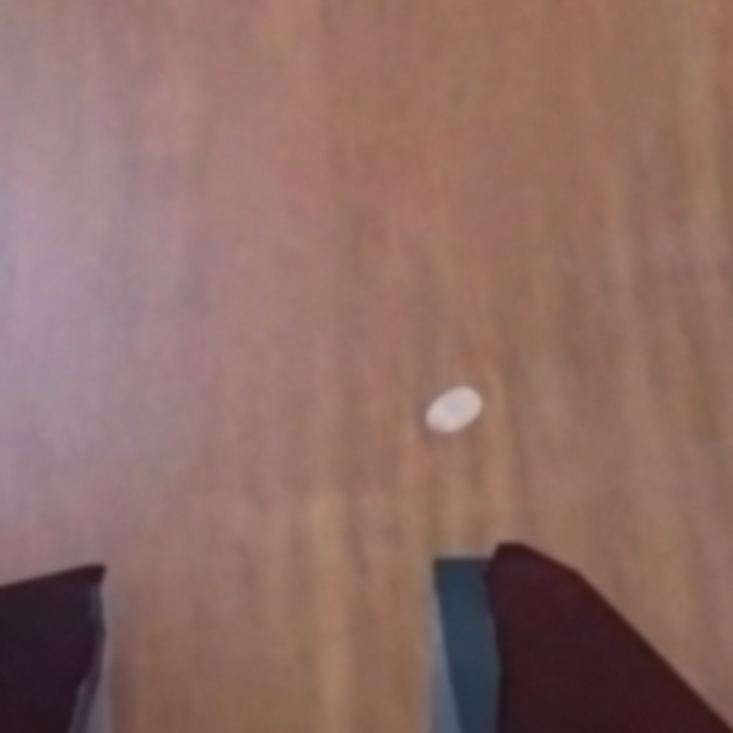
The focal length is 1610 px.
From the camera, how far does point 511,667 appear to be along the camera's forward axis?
10.4cm

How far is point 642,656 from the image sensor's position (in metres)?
0.106

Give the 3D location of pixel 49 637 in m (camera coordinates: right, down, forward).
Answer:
(-0.021, 0.018, 0.107)

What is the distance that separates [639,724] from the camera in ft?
0.322

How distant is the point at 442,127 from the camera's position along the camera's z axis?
177 millimetres

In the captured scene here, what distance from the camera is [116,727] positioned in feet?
0.504

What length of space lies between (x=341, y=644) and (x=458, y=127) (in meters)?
0.058

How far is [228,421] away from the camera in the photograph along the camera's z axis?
0.539 ft

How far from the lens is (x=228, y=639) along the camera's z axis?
0.157 metres

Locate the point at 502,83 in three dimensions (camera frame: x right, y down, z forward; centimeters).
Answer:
(1.5, -3.1, 17.9)

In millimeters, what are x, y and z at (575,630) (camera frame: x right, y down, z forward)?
(14, 17, 109)

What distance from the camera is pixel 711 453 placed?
16.8cm

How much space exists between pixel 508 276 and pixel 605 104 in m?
0.024

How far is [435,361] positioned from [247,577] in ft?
0.098

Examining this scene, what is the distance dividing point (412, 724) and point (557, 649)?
0.173 feet

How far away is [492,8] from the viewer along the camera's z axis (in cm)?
18.2
